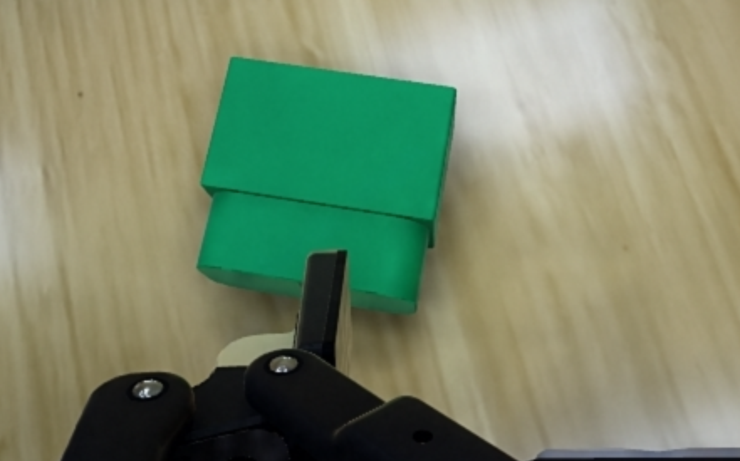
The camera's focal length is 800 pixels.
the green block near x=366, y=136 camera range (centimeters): 21
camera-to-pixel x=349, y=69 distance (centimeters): 25
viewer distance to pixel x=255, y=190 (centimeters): 21
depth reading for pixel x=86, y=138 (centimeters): 25
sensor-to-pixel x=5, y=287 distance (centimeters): 24
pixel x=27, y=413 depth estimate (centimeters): 23
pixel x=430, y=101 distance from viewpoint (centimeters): 21
